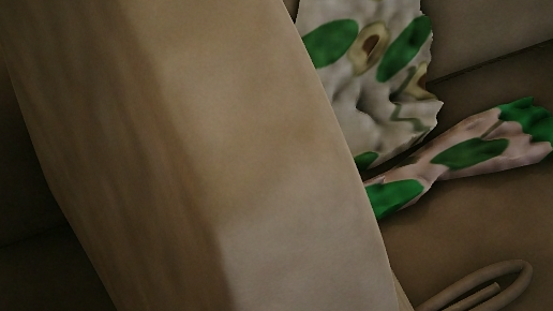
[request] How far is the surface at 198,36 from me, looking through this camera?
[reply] about 1.60 m
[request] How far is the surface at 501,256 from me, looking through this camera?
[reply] about 2.22 m
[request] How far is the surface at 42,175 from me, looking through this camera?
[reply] about 2.26 m
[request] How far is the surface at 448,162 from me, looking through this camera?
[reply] about 2.27 m
